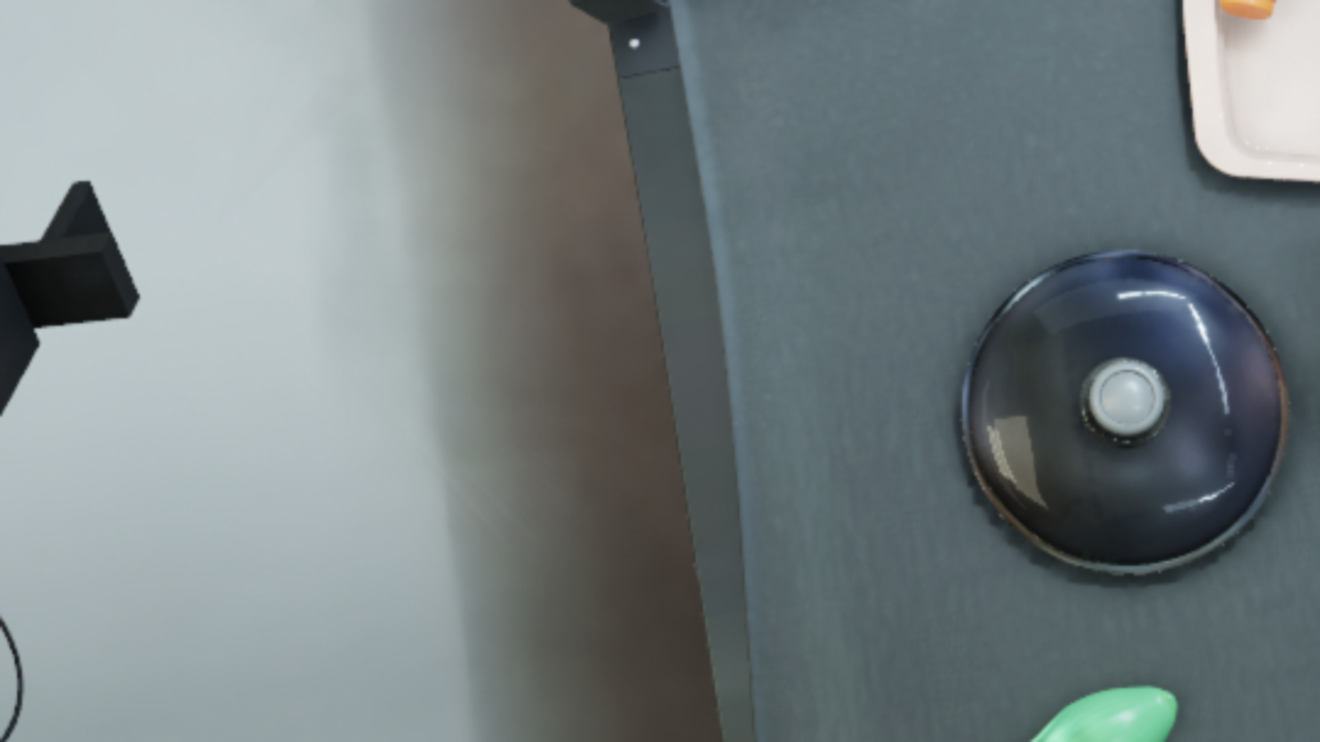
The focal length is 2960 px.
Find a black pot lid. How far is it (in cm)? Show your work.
Position in the image: (1088, 395)
Edge pixels: (1009, 296), (1241, 528)
Apparent span = √((1241 - 1009)² + (528 - 296)²) = 328 px
True span ≈ 12.0 cm
Depth = focal length × true span / apparent span = 2960 × 12.0 / 328 = 108.3 cm
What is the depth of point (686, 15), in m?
1.15
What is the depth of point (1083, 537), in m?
1.08
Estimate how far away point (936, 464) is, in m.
1.10
